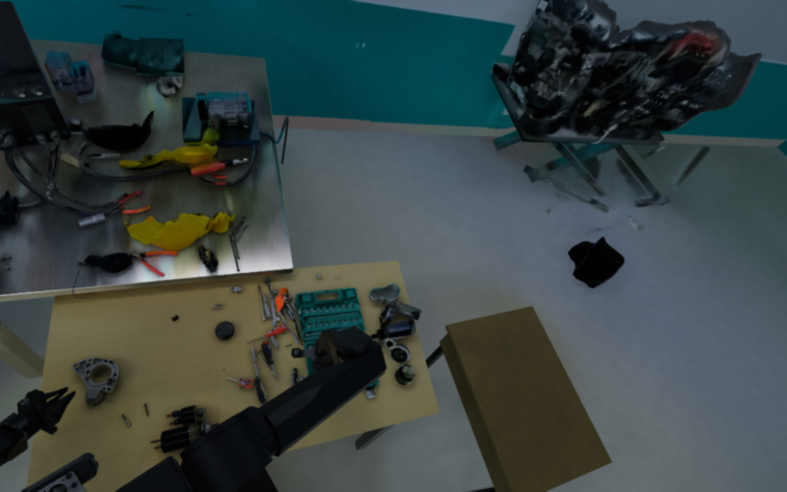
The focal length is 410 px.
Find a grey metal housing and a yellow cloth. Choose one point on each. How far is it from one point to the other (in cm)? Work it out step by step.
Grey metal housing: at (94, 390), depth: about 120.7 cm
Yellow cloth: at (192, 224), depth: about 153.8 cm
Gap across the image: about 51.3 cm
Depth gap = 153.8 - 120.7 = 33.1 cm
Distance = sqrt(gap across the image^2 + depth gap^2) = sqrt(51.3^2 + 33.1^2) = 61.1 cm
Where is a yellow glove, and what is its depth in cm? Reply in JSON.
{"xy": [183, 153], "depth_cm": 167.1}
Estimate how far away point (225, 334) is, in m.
1.403
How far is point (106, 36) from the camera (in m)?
1.949
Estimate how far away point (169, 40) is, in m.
2.053
